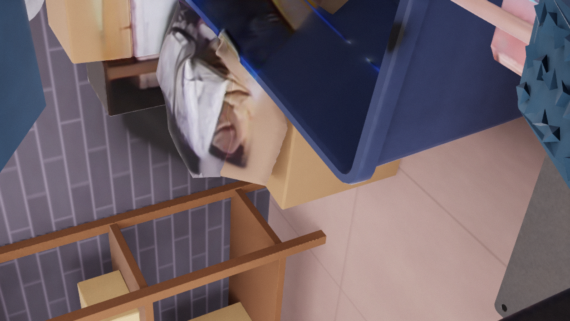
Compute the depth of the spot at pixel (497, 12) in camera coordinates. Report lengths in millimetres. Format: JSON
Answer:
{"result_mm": 497}
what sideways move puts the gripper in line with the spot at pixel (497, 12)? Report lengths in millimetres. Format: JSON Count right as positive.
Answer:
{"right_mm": 158}
